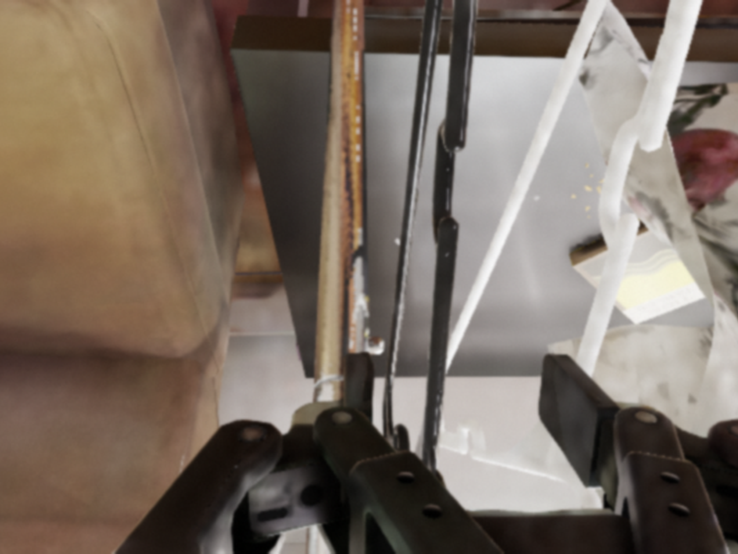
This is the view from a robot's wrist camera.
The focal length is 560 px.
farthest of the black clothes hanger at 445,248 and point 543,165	point 543,165
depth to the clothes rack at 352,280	0.269 meters
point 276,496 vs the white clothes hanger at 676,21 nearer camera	point 276,496
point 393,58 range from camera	0.438 meters
